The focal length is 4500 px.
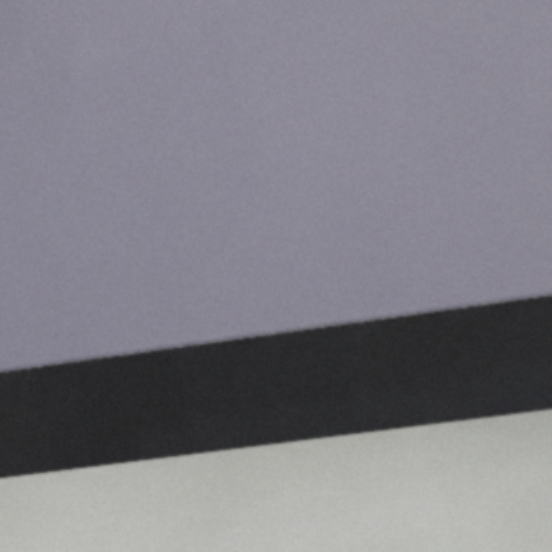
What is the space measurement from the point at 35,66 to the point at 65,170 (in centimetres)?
1.5

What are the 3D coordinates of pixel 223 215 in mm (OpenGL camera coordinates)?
(-7, 9, -634)

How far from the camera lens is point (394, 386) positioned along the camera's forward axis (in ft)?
4.61

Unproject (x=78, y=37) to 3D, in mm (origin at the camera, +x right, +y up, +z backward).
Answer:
(-28, 34, -634)

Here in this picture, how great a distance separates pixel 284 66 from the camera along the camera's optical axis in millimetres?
627

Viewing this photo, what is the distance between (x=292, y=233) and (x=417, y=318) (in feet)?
2.51

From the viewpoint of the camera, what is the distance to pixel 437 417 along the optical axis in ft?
4.60

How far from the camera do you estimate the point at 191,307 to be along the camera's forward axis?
0.64 m

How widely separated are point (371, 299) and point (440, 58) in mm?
36

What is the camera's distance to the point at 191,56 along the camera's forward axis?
0.63 meters

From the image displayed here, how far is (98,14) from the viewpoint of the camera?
0.63 m

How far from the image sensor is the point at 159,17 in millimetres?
630

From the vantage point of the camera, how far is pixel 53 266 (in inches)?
25.31

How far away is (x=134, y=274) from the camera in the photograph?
64.0 centimetres

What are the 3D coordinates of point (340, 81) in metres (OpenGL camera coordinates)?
(0.009, 0.027, -0.625)
